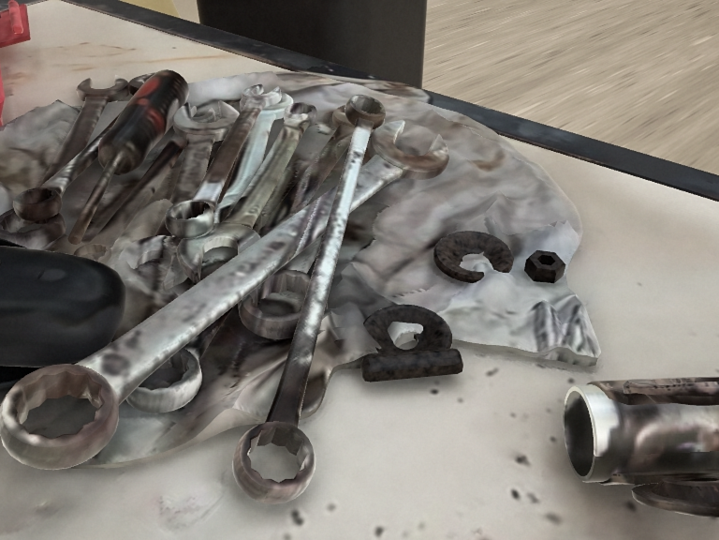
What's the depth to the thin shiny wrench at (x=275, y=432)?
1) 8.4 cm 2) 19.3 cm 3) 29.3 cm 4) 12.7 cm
2) 19.3 cm
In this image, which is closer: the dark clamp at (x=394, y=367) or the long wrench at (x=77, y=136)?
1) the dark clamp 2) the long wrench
1) the dark clamp
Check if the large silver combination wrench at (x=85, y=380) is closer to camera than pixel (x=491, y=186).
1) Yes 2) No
1) Yes
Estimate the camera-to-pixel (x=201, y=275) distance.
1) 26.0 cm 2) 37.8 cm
1) 26.0 cm
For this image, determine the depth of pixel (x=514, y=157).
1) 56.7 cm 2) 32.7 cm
2) 32.7 cm
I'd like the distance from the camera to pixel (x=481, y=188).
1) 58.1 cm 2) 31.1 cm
2) 31.1 cm
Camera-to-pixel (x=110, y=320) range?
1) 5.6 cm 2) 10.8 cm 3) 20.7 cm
3) 20.7 cm
